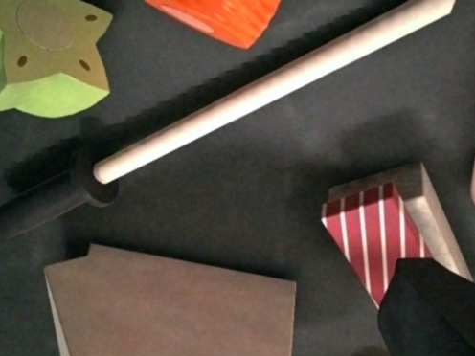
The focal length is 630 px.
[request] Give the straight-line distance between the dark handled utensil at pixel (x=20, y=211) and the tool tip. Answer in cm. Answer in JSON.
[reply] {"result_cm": 16.8}
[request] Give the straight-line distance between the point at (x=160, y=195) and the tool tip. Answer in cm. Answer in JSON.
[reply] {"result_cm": 16.3}
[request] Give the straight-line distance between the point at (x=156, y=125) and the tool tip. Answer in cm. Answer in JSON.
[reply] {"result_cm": 14.4}
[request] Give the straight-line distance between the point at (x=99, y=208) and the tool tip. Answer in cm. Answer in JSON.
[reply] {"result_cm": 17.9}
